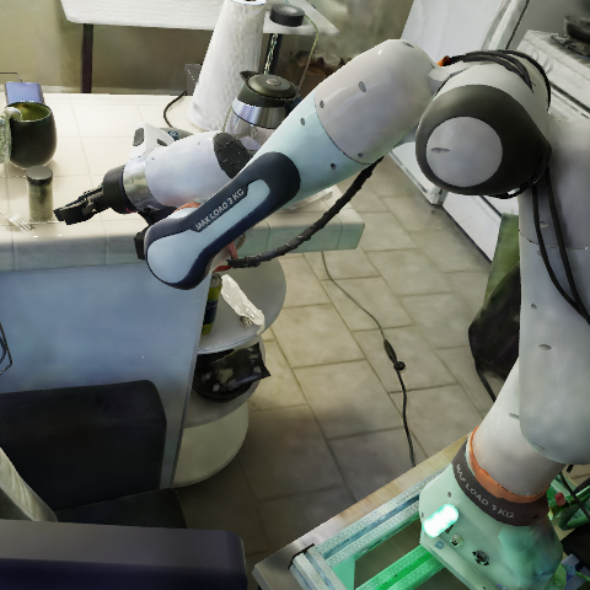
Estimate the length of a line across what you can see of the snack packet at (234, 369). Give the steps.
Real size ≈ 17.3 cm
Edges: (201, 381), (262, 359)
Apparent size = sqrt((262 - 201)^2 + (381 - 359)^2) = 65 px
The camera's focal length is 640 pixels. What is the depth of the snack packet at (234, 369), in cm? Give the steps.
Distance from the camera = focal length * real size / apparent size = 640 * 17.3 / 65 = 170.3 cm
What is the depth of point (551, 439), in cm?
67.2
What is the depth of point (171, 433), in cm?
156.5
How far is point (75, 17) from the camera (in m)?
2.448
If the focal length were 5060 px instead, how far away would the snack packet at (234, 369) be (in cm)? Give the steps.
Distance from the camera = focal length * real size / apparent size = 5060 * 17.3 / 65 = 1346.7 cm
